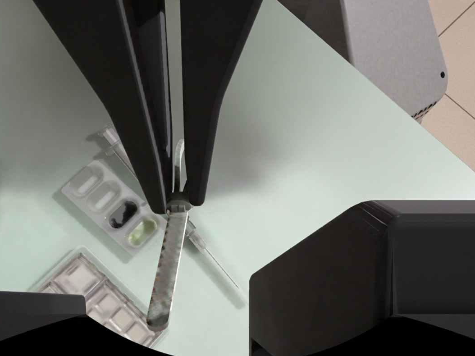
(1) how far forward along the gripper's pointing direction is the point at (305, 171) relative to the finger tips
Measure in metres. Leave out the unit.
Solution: 0.254
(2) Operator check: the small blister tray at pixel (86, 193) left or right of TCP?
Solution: left
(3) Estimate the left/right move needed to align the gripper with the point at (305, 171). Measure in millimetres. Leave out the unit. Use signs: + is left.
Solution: -60
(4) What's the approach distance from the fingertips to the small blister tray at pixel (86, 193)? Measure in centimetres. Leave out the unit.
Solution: 22.1
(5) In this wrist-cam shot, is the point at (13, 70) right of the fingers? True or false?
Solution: False
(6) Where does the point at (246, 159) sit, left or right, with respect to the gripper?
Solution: right
